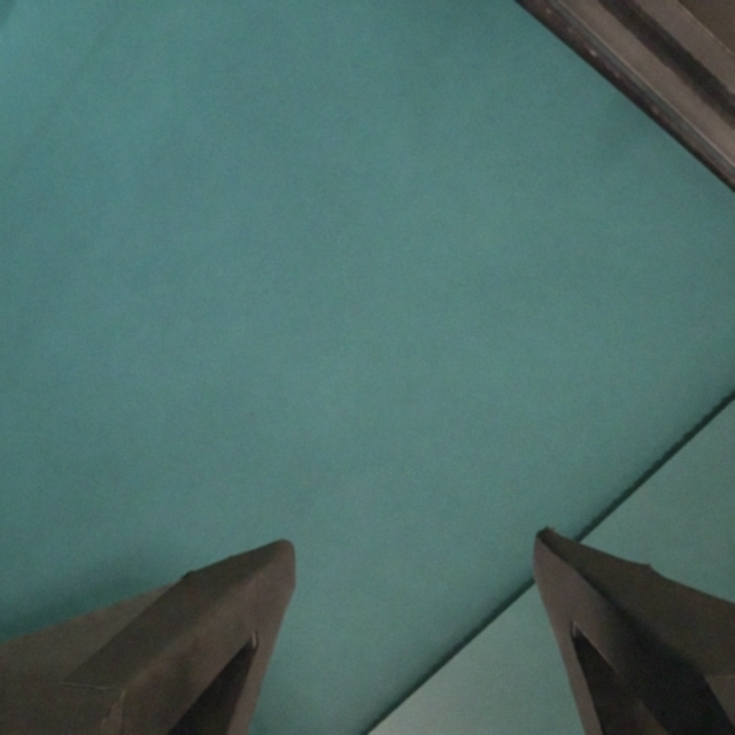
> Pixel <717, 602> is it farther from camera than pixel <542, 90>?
no
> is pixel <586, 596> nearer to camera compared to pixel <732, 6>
yes
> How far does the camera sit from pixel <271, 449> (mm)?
260
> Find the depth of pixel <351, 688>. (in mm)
276
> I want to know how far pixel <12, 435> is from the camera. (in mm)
274
